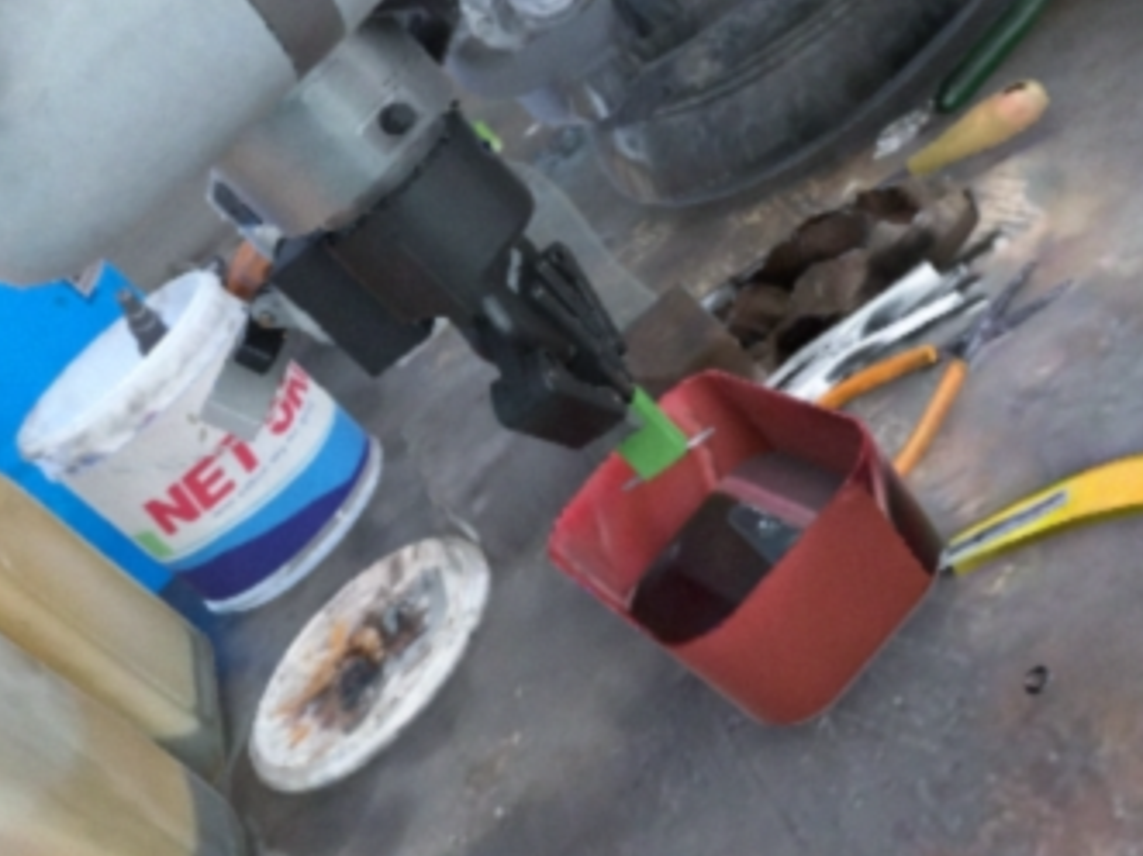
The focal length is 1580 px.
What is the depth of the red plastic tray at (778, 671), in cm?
67.9
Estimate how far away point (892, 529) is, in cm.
65.0
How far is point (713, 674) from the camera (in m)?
0.640
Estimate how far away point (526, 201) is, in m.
0.615
